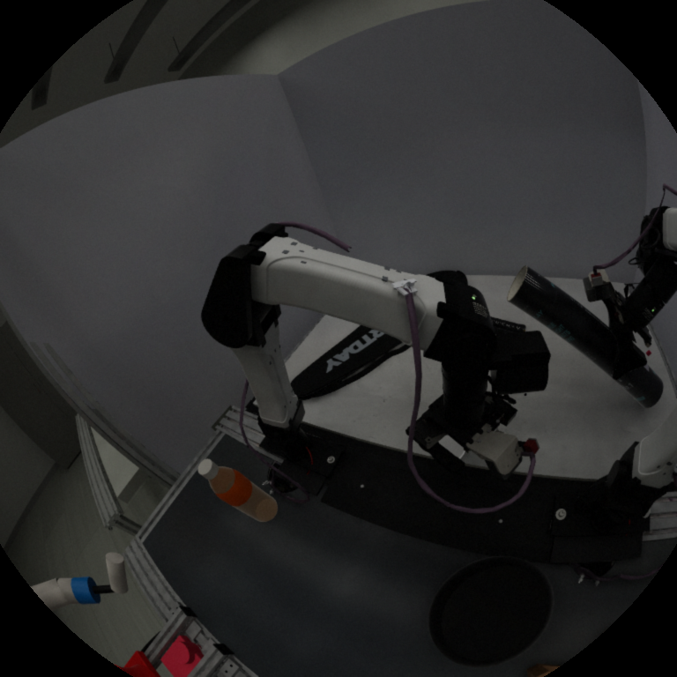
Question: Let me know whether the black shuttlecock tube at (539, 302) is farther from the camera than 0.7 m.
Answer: no

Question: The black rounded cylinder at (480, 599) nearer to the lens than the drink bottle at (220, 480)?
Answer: yes

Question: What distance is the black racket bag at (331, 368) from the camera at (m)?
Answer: 0.732

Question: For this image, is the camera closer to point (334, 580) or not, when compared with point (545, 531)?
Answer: no

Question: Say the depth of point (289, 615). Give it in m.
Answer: 0.278

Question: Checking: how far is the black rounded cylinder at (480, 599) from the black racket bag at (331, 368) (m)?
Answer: 0.622

